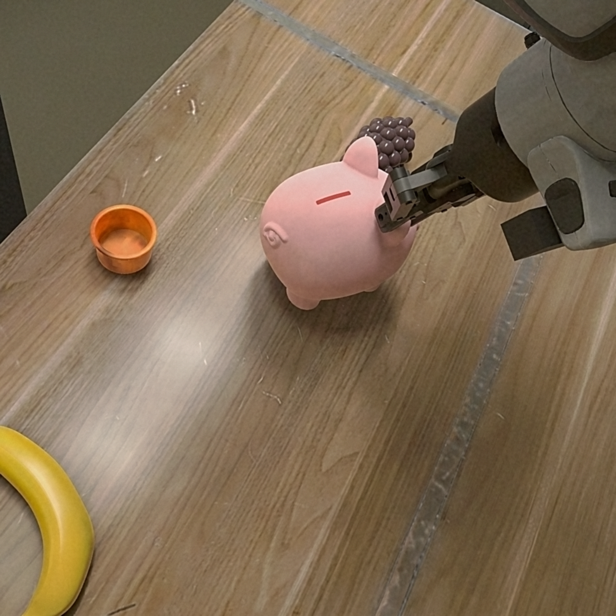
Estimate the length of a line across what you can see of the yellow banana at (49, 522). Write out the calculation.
Real span ≈ 12.7 cm
Edges: (38, 445), (63, 613)
Apparent span = √((63 − 38)² + (613 − 445)²) = 170 px
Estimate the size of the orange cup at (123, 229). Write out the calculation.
Real span ≈ 6.4 cm
Edges: (111, 270), (131, 206)
Apparent span = √((131 − 111)² + (270 − 206)²) = 67 px
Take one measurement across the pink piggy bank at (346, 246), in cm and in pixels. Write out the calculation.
Real span ≈ 12.5 cm
Edges: (304, 170), (371, 291)
Apparent span = √((371 − 304)² + (291 − 170)²) = 138 px
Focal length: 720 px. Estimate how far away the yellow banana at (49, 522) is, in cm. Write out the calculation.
Depth = focal length × real span / apparent span = 720 × 12.7 / 170 = 53.8 cm
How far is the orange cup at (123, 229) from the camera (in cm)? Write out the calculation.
Depth = focal length × real span / apparent span = 720 × 6.4 / 67 = 68.8 cm
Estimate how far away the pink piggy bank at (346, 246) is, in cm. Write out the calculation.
Depth = focal length × real span / apparent span = 720 × 12.5 / 138 = 65.2 cm
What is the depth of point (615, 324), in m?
0.791
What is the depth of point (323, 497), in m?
0.634
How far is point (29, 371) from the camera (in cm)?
63.0
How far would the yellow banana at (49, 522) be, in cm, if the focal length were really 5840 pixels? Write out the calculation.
Depth = focal length × real span / apparent span = 5840 × 12.7 / 170 = 436.3 cm
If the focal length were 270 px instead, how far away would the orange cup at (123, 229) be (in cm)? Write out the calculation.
Depth = focal length × real span / apparent span = 270 × 6.4 / 67 = 25.8 cm
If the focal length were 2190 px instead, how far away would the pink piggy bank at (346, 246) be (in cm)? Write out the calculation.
Depth = focal length × real span / apparent span = 2190 × 12.5 / 138 = 198.4 cm
